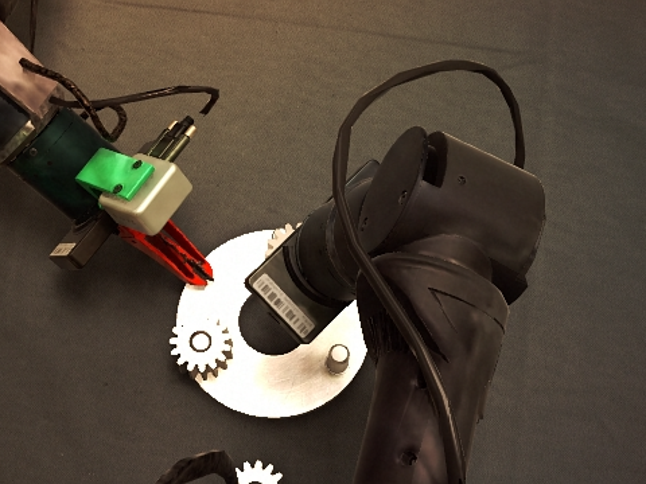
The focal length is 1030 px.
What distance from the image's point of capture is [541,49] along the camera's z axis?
821 mm

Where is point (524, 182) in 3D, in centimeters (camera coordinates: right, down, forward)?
(8.5, -2.5, 43.8)

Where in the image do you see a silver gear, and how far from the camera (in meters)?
[225, 344], 0.691 meters

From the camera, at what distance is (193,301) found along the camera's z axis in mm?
728

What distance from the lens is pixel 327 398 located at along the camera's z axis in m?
0.707

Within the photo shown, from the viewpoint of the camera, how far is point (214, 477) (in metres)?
0.693

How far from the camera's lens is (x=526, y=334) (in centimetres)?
73.7

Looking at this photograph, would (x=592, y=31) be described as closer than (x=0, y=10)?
No

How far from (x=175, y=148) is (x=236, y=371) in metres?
0.169

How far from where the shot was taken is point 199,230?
0.756 m

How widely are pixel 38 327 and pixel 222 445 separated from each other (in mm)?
156

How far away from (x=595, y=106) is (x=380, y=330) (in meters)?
0.443

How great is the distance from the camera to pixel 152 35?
813 millimetres

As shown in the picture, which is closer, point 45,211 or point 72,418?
point 72,418

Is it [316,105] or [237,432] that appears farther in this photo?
[316,105]

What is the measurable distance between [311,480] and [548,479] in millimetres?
161

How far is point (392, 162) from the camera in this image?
0.453m

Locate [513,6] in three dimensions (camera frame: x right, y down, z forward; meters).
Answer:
(0.154, -0.191, 0.834)
